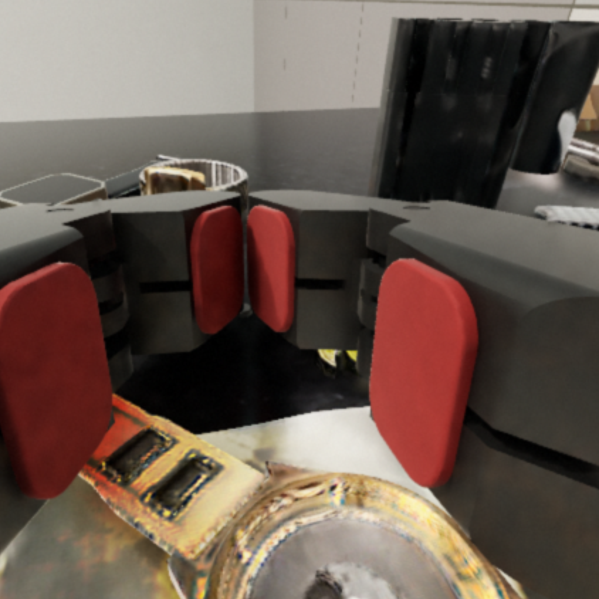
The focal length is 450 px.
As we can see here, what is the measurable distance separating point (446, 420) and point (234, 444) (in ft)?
0.215

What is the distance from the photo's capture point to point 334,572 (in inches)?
3.06

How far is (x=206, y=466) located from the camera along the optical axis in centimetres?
9.4

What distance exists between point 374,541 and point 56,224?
0.086 meters

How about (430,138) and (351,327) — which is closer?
(351,327)

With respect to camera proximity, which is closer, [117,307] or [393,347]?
[393,347]

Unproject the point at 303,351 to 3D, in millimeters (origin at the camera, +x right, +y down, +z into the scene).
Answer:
(1, 18, 154)

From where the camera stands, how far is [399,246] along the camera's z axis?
80 millimetres

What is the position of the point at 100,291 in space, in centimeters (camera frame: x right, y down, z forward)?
(-4.5, -0.1, 9.9)

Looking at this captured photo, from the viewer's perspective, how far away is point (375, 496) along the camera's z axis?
3.62 inches

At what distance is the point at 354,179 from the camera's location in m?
0.313

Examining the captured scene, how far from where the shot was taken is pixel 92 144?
1.204ft

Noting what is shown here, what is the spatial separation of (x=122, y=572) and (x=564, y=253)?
0.095 m

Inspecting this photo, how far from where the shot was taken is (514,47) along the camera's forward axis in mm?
201

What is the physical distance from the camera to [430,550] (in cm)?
8.4

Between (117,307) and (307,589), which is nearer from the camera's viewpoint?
(307,589)

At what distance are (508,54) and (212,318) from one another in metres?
0.168
